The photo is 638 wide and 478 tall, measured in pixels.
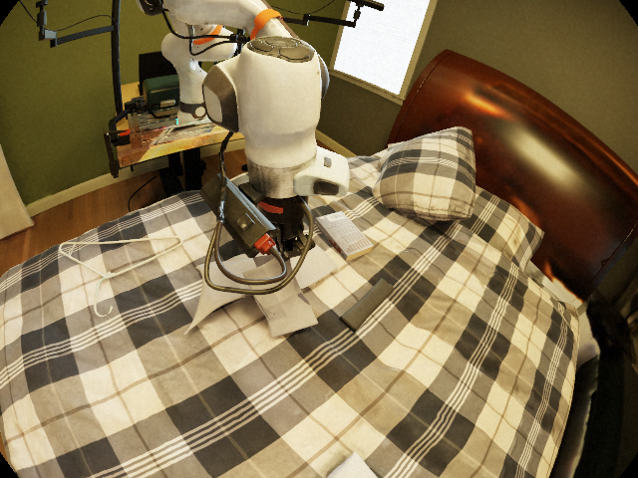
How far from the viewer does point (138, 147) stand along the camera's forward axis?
0.657m

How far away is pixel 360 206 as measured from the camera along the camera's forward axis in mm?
975

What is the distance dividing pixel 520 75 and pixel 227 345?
2078 millimetres

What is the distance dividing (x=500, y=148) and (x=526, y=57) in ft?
2.475

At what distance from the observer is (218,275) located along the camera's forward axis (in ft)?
1.848

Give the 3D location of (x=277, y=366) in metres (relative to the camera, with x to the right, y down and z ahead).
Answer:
(-0.088, 0.273, 0.513)

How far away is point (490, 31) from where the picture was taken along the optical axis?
1122 millimetres

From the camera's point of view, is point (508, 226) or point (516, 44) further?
point (516, 44)

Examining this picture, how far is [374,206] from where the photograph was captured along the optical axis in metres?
0.978

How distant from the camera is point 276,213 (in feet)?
1.136

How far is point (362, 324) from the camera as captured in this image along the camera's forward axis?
0.623m

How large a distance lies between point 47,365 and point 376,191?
46.16 inches

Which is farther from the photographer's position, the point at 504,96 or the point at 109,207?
the point at 109,207

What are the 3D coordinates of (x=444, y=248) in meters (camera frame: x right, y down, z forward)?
(0.440, 0.033, 0.860)

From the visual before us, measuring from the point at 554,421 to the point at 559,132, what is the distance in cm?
139.6

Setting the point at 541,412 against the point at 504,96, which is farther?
the point at 504,96

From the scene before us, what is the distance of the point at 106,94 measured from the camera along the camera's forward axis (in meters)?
1.216
